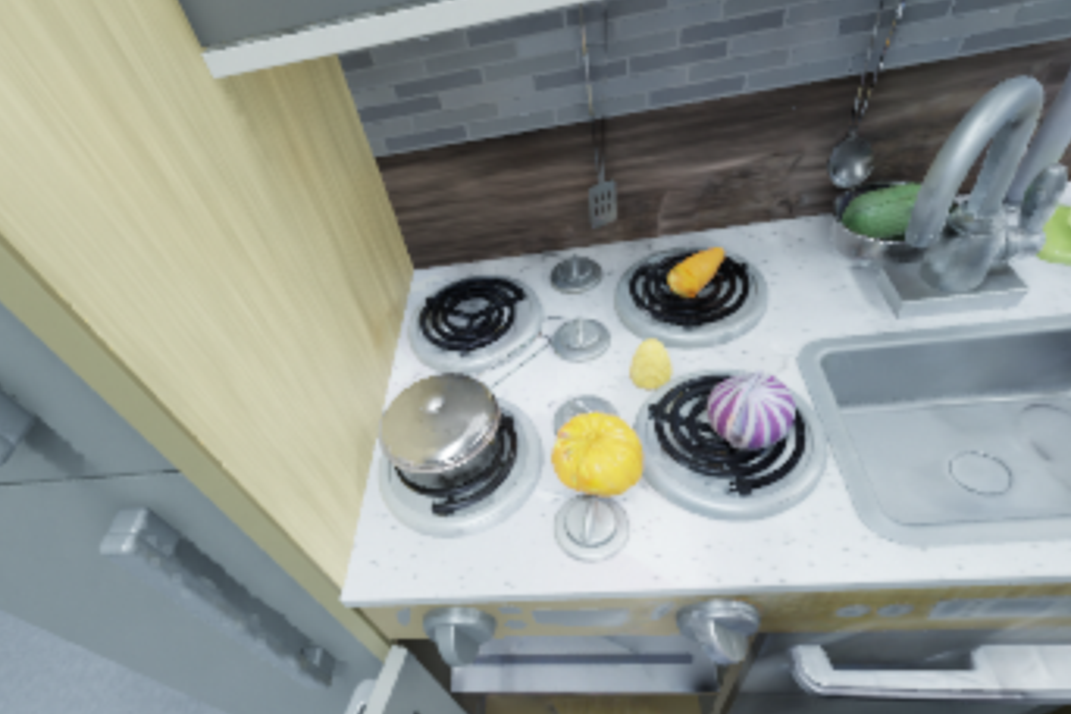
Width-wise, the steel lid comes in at 8.5 cm.
